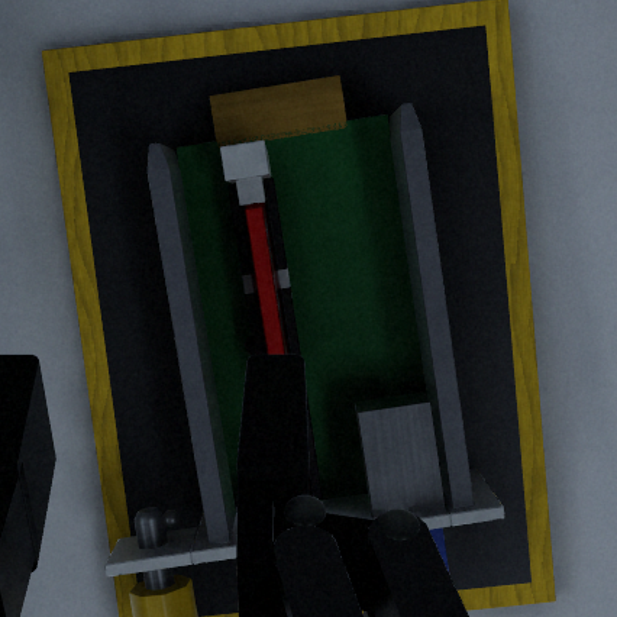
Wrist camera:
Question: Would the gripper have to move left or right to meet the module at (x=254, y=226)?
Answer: Right.

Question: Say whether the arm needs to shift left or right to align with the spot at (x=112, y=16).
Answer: Left.

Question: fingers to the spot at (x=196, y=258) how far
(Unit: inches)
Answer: Roughly 5.3 inches.

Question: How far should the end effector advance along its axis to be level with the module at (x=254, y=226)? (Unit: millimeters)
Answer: Roughly 107 millimeters.

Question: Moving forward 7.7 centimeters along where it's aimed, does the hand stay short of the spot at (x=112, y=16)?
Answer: Yep.

